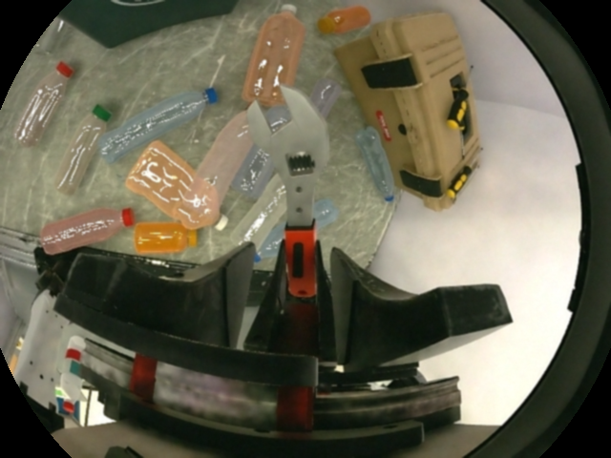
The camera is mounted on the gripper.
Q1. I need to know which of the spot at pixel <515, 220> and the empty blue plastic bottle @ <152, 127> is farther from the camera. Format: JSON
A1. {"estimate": "spot at pixel <515, 220>"}

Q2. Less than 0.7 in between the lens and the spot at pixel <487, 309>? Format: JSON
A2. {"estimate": false}

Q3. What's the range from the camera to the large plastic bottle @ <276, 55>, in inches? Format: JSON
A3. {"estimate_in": 11.7}

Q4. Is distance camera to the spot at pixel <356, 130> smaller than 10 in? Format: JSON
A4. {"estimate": false}

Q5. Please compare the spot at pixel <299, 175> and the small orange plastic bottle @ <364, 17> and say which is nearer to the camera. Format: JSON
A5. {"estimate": "spot at pixel <299, 175>"}

